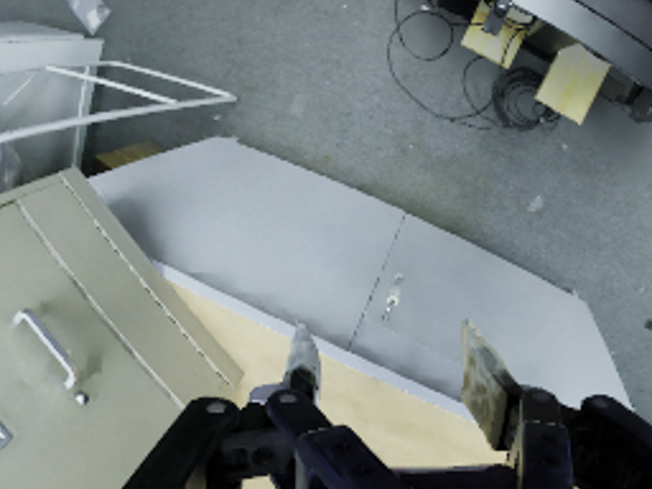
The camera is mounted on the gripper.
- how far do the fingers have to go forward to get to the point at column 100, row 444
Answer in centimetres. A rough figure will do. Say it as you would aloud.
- nineteen centimetres
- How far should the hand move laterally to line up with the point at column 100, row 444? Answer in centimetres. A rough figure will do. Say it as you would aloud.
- twenty-four centimetres left
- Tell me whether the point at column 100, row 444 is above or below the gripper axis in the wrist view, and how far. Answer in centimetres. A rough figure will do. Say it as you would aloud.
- twenty centimetres down
